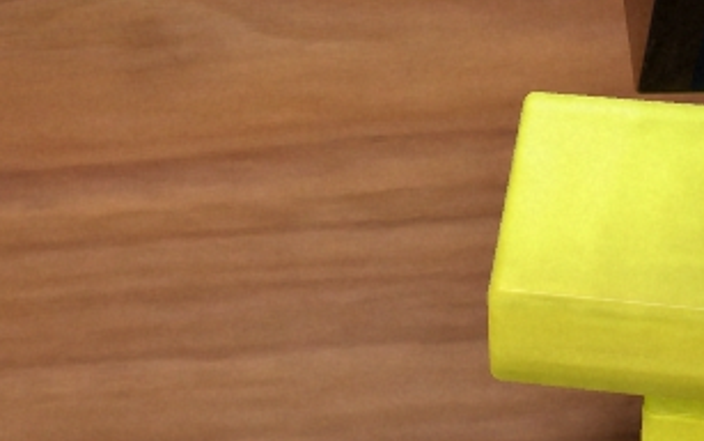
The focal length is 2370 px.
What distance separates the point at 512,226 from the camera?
243 mm

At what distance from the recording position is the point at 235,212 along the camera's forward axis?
0.31 m

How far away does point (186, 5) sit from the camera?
0.33 m

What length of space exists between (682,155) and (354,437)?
0.06m

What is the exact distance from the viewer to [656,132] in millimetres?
250

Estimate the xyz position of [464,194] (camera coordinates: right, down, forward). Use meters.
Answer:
(0.014, -0.003, 0.306)

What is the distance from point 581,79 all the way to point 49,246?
0.07 meters

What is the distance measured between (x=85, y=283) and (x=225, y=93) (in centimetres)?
3.6

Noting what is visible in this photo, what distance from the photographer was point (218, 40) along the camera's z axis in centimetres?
32.7

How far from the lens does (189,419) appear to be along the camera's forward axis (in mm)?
287

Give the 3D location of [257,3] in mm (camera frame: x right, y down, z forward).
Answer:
(-13, -30, 331)

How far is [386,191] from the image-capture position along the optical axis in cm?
30.7

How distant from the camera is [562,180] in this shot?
246 mm

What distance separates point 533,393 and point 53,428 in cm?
5.8

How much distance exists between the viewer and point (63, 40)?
0.33 metres

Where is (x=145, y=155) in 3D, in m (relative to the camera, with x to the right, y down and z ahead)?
(-0.027, -0.009, 0.315)

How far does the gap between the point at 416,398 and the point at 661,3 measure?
89 millimetres
